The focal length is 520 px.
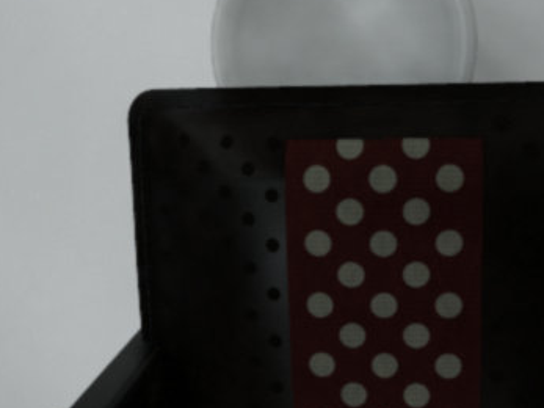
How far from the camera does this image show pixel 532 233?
0.075 m

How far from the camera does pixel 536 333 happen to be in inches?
3.01

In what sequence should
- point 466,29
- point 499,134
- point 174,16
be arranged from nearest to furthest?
point 499,134 < point 466,29 < point 174,16

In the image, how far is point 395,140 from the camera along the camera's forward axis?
78 mm

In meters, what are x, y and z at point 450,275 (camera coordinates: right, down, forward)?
(0.028, 0.011, 0.078)

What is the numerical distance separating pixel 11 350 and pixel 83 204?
4.24 inches

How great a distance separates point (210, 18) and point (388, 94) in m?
0.207

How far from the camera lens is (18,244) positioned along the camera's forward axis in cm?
32.3

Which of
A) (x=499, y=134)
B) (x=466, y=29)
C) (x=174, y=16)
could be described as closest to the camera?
(x=499, y=134)

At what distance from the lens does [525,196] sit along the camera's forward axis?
7.4 centimetres

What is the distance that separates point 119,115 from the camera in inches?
11.44

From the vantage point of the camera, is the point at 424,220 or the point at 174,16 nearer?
the point at 424,220

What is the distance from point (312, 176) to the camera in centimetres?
7.9

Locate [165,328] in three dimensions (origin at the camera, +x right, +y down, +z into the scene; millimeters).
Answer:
(-18, 22, 95)

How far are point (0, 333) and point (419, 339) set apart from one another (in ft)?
1.062

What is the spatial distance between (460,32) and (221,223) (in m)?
0.081

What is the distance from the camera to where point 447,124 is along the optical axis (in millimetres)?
77

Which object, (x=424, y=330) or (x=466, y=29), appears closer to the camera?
(x=424, y=330)

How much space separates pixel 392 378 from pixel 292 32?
9.2 centimetres

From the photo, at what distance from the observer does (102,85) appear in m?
0.289

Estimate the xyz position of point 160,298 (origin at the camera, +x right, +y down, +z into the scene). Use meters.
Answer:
(-0.019, 0.016, 0.094)
